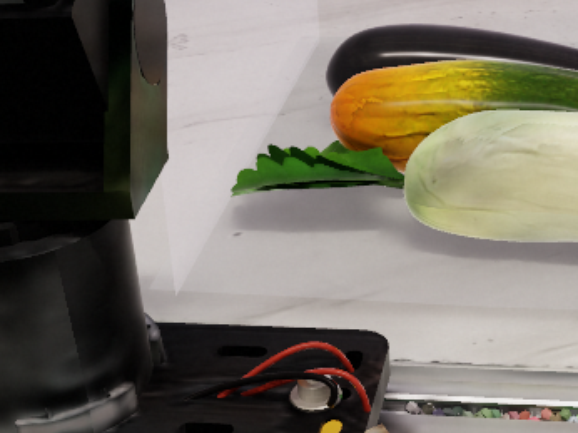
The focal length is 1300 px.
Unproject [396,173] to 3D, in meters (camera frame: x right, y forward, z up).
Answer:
(0.041, 0.496, 0.017)

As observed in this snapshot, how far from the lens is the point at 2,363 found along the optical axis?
35.9cm

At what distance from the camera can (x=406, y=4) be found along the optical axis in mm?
751

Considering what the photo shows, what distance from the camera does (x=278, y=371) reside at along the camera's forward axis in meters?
0.39

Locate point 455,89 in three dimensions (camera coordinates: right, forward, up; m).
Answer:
(0.065, 0.505, 0.050)

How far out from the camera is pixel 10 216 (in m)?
0.35

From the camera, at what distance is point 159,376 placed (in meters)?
0.40

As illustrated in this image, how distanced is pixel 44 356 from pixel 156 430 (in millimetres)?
38

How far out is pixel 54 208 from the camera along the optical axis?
34.8 cm

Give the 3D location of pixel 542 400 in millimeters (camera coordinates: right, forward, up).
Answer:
(80, 405, -58)

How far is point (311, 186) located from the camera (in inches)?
19.81

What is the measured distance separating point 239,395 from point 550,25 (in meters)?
0.39

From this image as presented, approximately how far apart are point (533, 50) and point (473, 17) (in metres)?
0.17

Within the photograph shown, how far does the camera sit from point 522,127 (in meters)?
0.46

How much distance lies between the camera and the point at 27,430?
364mm

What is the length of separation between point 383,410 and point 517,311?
64mm
